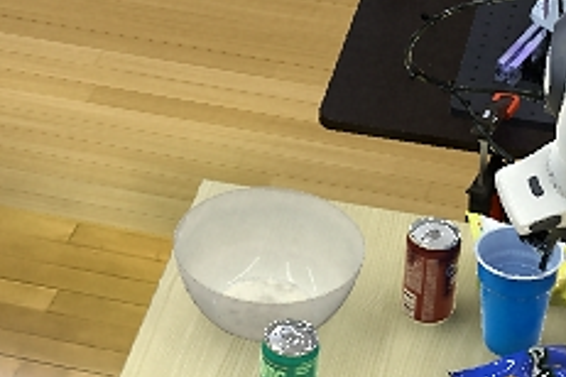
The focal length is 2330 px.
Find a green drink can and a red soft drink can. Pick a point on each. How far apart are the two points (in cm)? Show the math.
Green drink can: pixel (295, 348), depth ≈ 225.7 cm
Red soft drink can: pixel (427, 302), depth ≈ 243.0 cm
Offset in the image plane ≈ 14.5 cm
Depth offset = 243.0 - 225.7 = 17.3 cm
Straight-line distance = √(offset in the image plane² + depth offset²) = √(14.5² + 17.3²) = 22.6 cm
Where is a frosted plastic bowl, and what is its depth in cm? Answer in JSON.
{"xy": [231, 260], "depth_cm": 250.7}
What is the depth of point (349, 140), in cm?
400.8
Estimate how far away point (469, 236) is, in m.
2.59
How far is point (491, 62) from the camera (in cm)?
276.0
